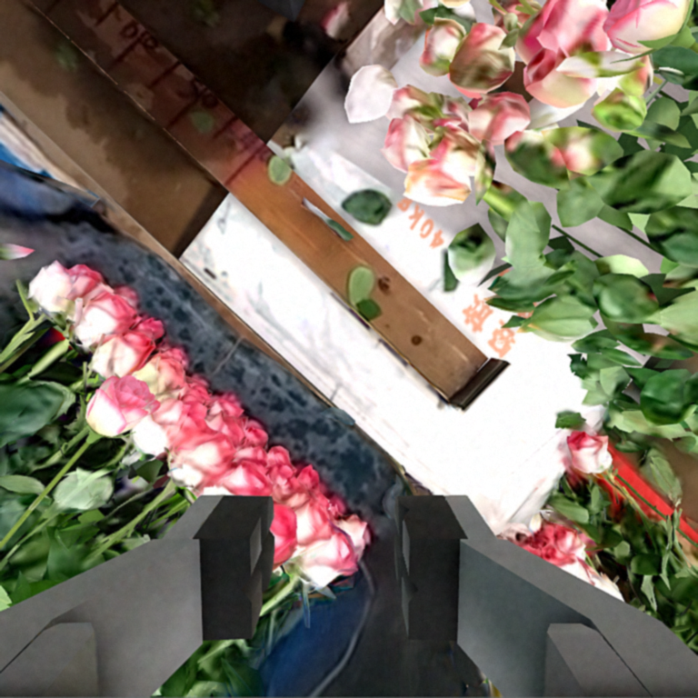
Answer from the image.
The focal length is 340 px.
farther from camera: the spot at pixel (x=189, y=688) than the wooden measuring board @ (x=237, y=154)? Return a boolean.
false

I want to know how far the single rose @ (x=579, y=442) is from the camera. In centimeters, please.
approximately 44.7 centimeters

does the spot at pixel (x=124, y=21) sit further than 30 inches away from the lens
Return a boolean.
false

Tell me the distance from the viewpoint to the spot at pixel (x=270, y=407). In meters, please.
approximately 0.381 meters

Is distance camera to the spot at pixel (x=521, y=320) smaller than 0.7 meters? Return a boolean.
true

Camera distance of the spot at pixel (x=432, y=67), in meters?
approximately 0.362 meters

